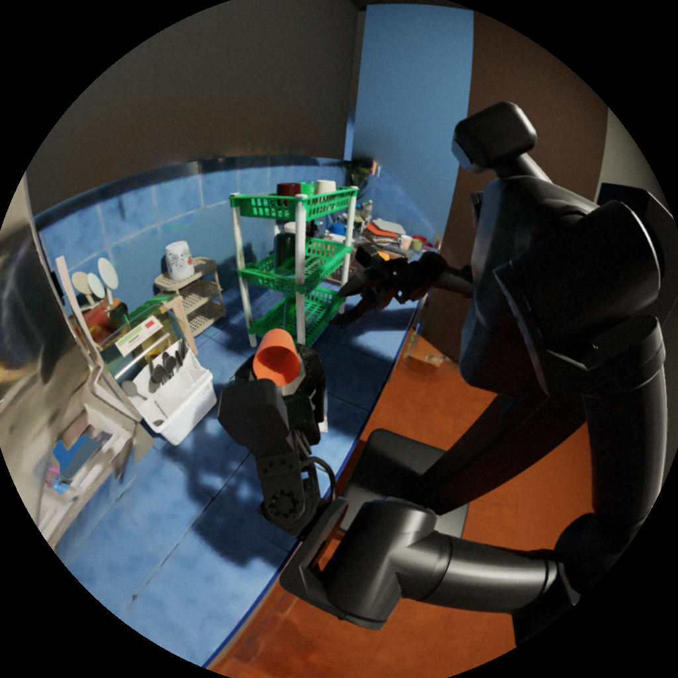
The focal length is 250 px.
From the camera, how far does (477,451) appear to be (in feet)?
1.723

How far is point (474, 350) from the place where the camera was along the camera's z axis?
1.185ft

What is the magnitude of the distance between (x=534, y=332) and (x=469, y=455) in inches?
23.12

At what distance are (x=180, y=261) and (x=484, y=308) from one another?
80.8 centimetres

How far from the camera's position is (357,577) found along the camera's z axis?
0.411 ft

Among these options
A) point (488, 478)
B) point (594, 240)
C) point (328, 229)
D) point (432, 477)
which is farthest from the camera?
point (328, 229)

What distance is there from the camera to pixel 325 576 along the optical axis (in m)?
0.137

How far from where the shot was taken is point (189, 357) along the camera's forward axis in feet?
1.815

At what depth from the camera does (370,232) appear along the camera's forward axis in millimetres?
1761

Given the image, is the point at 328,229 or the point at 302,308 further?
the point at 328,229

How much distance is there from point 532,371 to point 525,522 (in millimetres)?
1596

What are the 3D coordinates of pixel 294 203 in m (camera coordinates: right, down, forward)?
(-0.095, -0.287, 0.461)

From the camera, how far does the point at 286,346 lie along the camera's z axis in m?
0.340

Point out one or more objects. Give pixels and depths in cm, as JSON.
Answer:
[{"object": "orange cup", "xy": [274, 355], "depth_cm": 42.5}]

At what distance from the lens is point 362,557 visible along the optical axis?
13.9cm

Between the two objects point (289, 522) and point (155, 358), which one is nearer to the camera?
point (289, 522)

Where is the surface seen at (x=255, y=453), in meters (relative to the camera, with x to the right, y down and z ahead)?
(-0.072, 0.100, 0.190)

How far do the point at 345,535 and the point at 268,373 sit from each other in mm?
269
